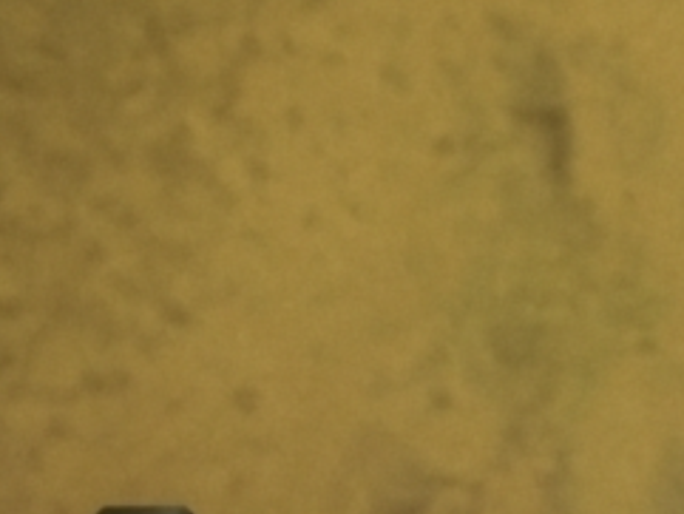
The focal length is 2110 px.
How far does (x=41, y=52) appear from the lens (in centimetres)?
22.1

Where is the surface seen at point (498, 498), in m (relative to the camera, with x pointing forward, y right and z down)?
(0.232, 0.017, 0.027)

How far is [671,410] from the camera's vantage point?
22.7 centimetres

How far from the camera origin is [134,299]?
0.750 feet

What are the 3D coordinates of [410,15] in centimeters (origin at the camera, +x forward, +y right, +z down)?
(21.6, 0.7, -2.5)

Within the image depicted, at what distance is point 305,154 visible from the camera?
222mm

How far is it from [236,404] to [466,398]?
2.5 cm

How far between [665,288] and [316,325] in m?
0.038

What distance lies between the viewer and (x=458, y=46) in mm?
217

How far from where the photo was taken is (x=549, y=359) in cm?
22.7

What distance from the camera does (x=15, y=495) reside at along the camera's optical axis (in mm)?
237

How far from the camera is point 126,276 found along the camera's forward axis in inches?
8.97

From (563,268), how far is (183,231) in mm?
40

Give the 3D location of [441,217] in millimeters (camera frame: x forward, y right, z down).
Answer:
(223, 10, -4)

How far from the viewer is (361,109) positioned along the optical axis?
0.721 ft
